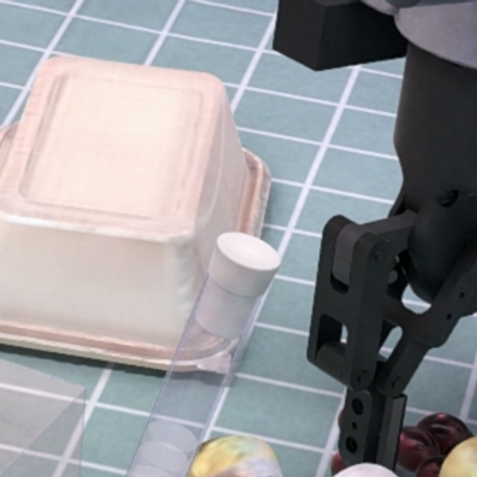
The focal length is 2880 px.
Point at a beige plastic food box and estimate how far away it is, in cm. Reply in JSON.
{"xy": [118, 144], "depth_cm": 122.0}
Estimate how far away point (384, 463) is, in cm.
106.1
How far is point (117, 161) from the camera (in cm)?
120.9
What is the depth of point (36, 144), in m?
1.22
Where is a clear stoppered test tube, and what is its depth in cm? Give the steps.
Location: (219, 345)
Endpoints: (146, 422), (201, 445)
Apparent size = √((201 - 146)² + (445 - 422)²) = 60 px
Real size ≈ 1.9 cm
Distance = focal length × real size / apparent size = 2880 × 1.9 / 60 = 91.2 cm
